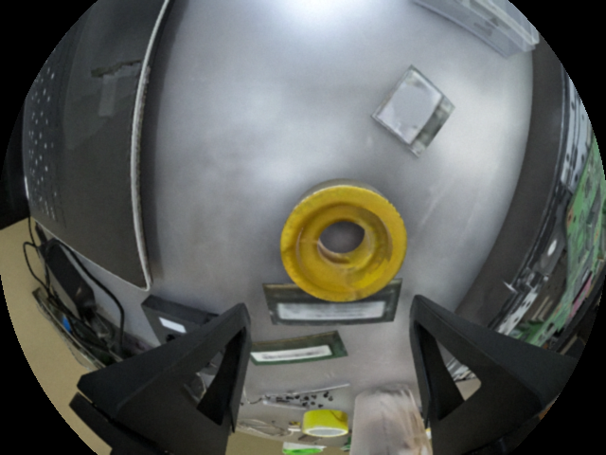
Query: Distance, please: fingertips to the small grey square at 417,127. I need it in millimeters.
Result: Looks like 88 millimeters.
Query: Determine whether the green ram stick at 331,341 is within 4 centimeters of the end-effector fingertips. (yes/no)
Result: Yes
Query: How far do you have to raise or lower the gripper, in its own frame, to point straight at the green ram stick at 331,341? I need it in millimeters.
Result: The gripper should go 29 millimeters down.
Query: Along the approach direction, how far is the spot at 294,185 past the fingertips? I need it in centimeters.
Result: The spot at 294,185 is 1.0 centimeters ahead.
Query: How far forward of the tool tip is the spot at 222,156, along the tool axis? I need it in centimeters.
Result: The spot at 222,156 is 1.1 centimeters ahead.
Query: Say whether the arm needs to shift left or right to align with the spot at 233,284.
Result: Left!
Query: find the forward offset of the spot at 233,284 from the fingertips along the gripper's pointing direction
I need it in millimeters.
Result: Approximately 10 millimeters.
